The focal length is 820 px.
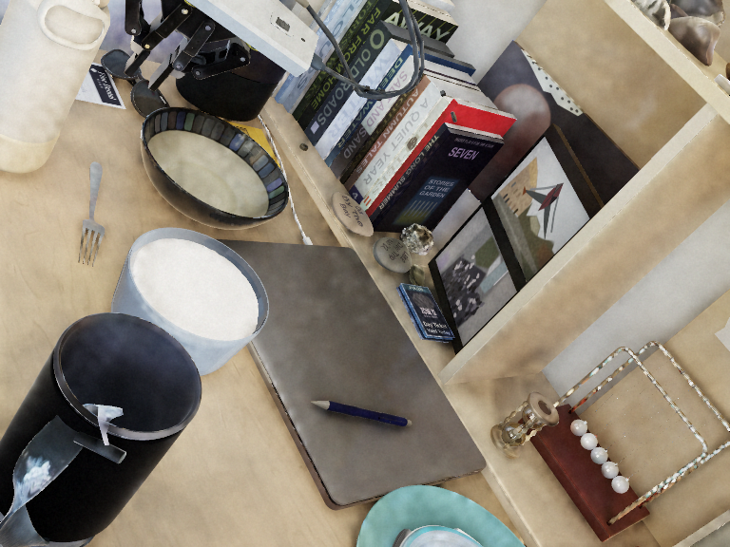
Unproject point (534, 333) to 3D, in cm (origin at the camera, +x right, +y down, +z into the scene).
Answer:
(22.0, 7.8, 106.3)

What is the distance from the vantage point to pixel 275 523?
0.76 m

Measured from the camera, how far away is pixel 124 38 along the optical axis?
1.28m

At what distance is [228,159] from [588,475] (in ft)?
2.07

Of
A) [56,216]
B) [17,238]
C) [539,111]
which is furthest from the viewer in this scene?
[539,111]

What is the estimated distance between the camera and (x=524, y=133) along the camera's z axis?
1221 millimetres

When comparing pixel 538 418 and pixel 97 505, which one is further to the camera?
pixel 538 418

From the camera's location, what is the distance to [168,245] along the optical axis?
2.761 feet

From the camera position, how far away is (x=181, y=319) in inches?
30.58

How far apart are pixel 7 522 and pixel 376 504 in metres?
0.40

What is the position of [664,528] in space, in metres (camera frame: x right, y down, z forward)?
(0.392, 0.334, 1.073)

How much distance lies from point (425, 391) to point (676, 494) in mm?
362

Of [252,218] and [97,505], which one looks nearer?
[97,505]

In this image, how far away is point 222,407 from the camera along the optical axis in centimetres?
82.6

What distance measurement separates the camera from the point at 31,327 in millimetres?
759

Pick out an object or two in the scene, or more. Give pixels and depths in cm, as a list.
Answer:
- bowl (226, 174): 109.7 cm
- small hourglass (540, 418): 97.7 cm

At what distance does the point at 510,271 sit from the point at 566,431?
0.23 meters

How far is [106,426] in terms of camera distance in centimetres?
50.0
